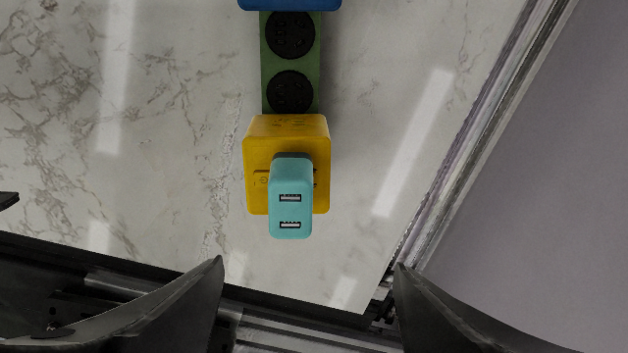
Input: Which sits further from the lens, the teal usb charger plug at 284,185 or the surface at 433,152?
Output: The more distant is the surface at 433,152.
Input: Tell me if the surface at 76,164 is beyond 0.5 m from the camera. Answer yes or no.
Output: No
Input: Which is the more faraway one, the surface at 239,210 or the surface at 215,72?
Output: The surface at 239,210 sits farther back.
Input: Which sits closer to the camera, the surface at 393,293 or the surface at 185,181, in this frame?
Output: The closer one is the surface at 393,293.
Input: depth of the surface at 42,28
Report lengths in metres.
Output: The surface at 42,28 sits about 0.291 m away.
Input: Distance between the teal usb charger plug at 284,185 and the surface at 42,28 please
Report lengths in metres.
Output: Around 0.250 m.
